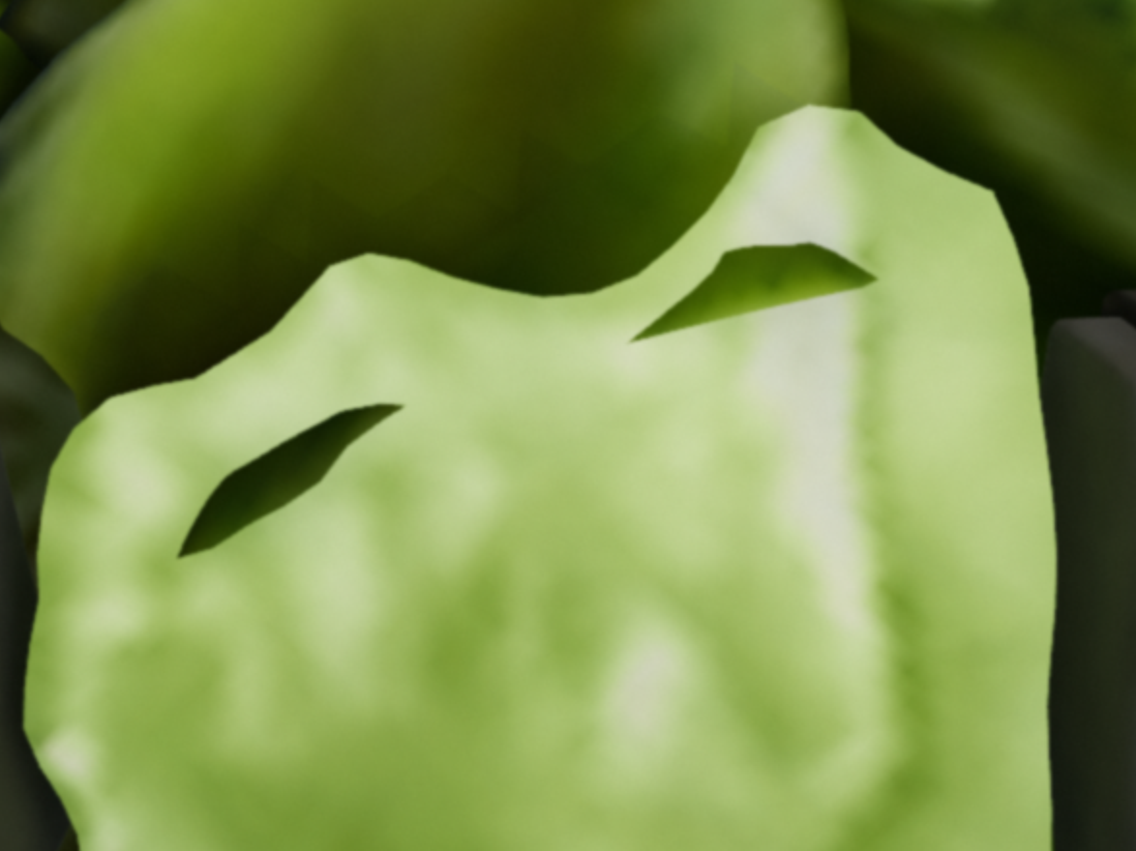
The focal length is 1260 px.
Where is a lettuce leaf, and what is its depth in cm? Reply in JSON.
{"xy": [771, 701], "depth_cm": 5.9}
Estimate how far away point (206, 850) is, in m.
0.063
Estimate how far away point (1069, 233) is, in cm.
6.9
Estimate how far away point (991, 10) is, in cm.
7.1
